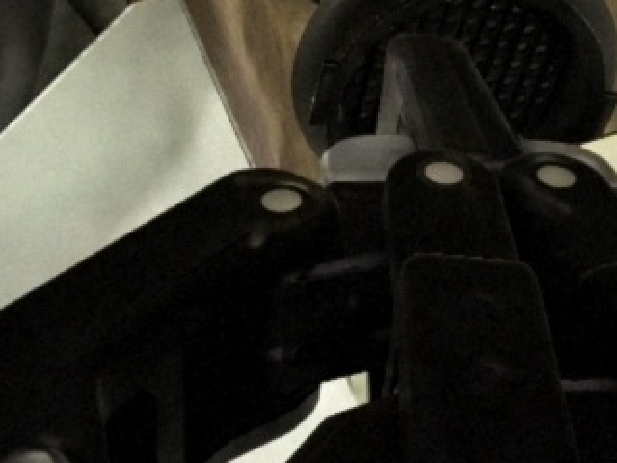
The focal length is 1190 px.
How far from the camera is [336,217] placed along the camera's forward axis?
0.121m

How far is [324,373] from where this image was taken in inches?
5.05

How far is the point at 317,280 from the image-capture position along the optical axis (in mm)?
121

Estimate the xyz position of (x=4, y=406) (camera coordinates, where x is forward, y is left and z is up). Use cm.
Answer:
(9.2, 2.3, -1.3)

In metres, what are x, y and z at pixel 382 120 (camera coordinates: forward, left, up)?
(0.169, -0.010, 0.016)

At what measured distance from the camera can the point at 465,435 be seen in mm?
88

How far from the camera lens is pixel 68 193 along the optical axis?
24.4 cm

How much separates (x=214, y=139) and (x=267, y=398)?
6.17 inches

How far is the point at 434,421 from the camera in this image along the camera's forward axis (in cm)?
8.8

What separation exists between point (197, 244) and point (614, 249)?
0.041m

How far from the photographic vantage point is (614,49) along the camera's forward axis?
0.988ft

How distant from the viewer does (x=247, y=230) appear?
11.6 centimetres

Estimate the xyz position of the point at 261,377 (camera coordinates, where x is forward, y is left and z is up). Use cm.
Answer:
(12.7, 0.5, -1.5)

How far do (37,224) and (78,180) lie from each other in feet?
0.044

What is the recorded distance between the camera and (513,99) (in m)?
0.301
